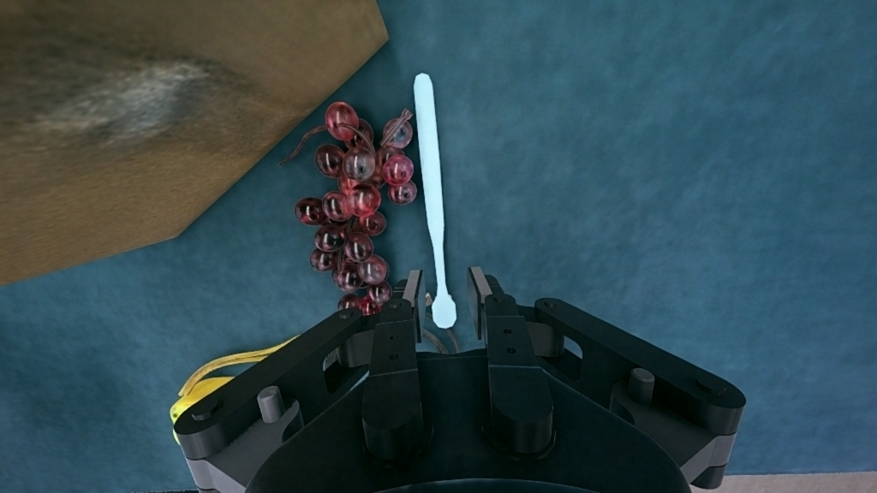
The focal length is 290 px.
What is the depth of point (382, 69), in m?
0.199
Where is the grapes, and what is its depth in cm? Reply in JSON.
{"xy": [335, 240], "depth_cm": 17.9}
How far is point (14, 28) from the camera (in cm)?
6.5
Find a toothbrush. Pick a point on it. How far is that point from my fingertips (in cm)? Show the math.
Where the fingertips would meet: at (446, 290), depth ~ 15.4 cm
Toothbrush: at (424, 101), depth ~ 19.8 cm
Forward = object depth - fingertip depth = 19.8 - 15.4 = 4.4 cm
Right of the fingertips ~ -1.4 cm
Down from the fingertips ~ -12.3 cm
Total distance = sqrt(forward**2 + right**2 + down**2) = sqrt(4.4**2 + (-1.4)**2 + (-12.3)**2) = 13.1 cm
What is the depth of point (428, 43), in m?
0.195
